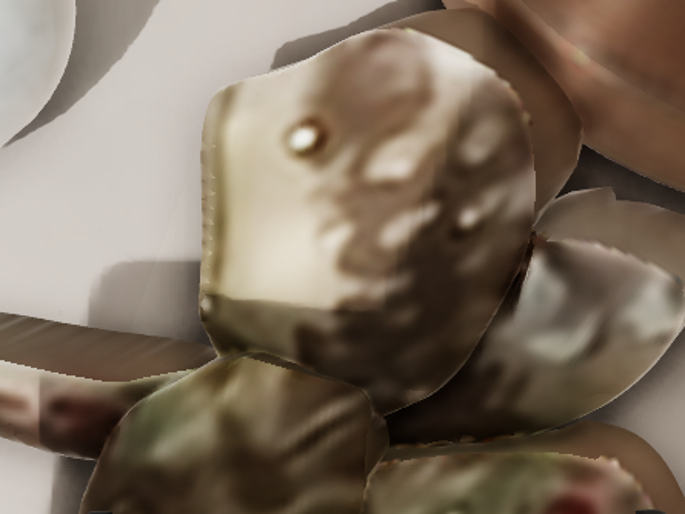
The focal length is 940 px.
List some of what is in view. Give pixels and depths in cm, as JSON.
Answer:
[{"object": "glossy brown ornament", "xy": [360, 327], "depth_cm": 10.8}]

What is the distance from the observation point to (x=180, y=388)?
109 millimetres

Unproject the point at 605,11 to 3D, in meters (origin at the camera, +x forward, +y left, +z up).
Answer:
(0.109, -0.030, 0.028)

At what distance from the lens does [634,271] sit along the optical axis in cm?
10.8

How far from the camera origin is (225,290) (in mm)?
112

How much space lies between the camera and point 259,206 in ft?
0.35

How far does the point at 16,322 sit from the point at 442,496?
0.06 m

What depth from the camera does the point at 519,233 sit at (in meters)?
0.11

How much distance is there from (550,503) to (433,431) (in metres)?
0.01

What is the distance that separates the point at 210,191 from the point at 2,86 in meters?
0.03

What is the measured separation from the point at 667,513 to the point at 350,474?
3.7 centimetres

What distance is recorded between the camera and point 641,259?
4.31 inches

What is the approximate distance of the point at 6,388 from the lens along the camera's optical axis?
0.11 meters

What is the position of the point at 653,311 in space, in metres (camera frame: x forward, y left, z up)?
(0.109, -0.035, -0.006)

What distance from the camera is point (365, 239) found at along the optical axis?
10.9 centimetres
